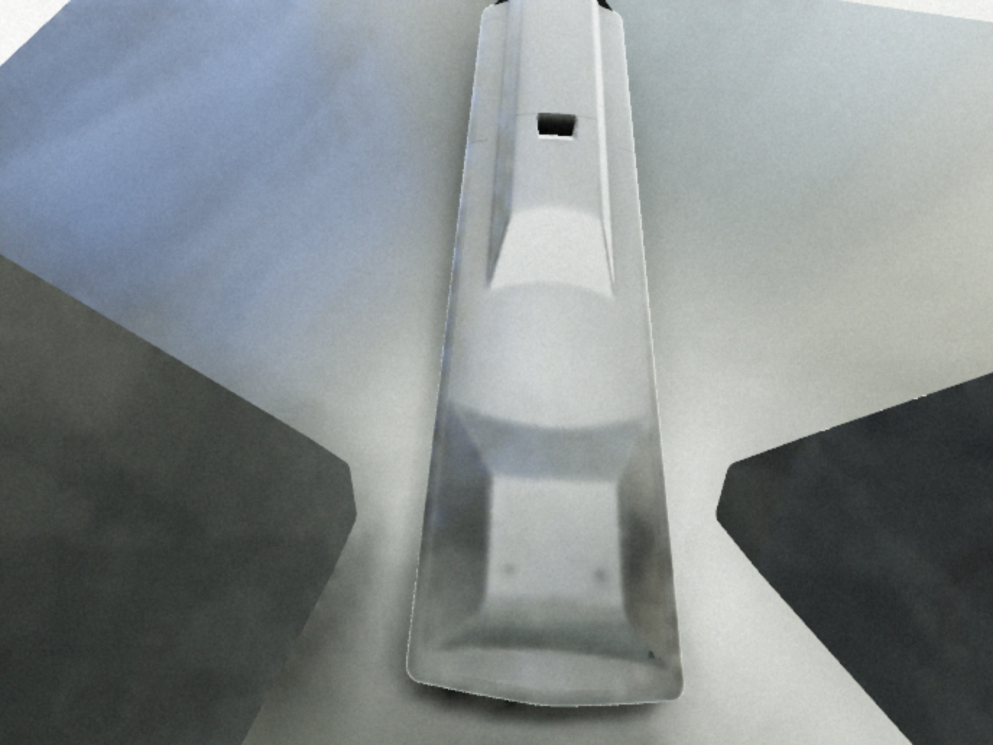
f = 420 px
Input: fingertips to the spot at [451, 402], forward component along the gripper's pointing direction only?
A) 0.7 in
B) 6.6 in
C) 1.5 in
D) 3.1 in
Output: A
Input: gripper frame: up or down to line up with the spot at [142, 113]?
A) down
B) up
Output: B
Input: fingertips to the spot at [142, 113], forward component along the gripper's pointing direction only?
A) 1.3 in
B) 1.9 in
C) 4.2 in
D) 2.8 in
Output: C
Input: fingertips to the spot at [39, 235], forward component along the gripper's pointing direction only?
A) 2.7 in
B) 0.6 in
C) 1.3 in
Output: A
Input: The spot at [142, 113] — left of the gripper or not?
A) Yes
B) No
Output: A
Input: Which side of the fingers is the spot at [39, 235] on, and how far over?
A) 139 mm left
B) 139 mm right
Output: A
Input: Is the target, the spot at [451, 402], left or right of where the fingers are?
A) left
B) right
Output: A
